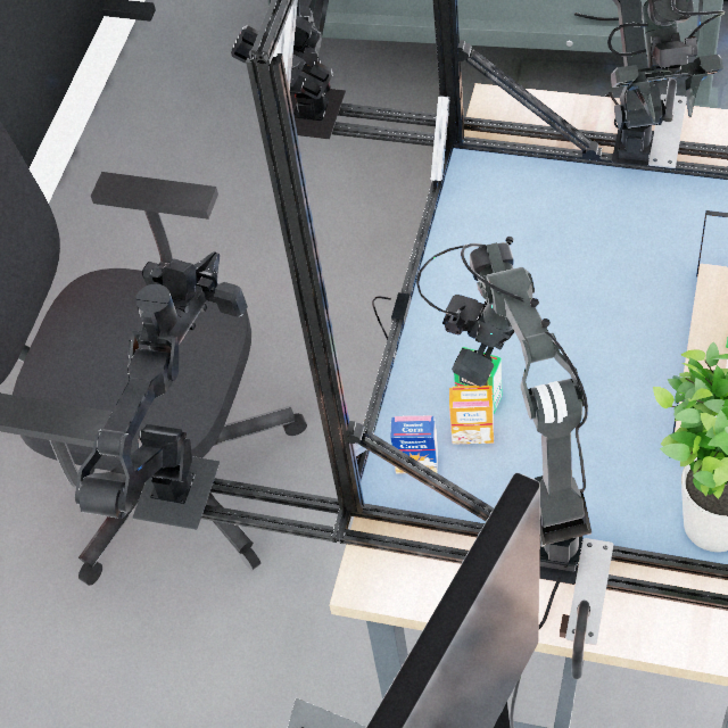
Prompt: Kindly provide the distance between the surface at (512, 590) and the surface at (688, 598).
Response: The surface at (688, 598) lies at a distance from the surface at (512, 590) of about 0.6 m.

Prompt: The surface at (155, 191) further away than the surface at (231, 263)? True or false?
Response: False.

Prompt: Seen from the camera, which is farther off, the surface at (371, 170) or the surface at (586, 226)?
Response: Between the surface at (371, 170) and the surface at (586, 226), the object deeper in the scene is the surface at (371, 170).

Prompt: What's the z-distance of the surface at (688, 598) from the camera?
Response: The camera is separated from the surface at (688, 598) by 2.4 m.

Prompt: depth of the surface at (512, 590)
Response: Measured from the camera, the surface at (512, 590) is 1.9 m away.

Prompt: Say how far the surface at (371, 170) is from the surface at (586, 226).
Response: The estimated distance from the surface at (586, 226) to the surface at (371, 170) is 1.3 m.

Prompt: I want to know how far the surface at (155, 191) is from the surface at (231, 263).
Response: distance from the surface at (155, 191) to the surface at (231, 263) is roughly 0.8 m

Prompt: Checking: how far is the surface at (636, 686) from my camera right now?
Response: The camera sees the surface at (636, 686) at a depth of 3.2 m.

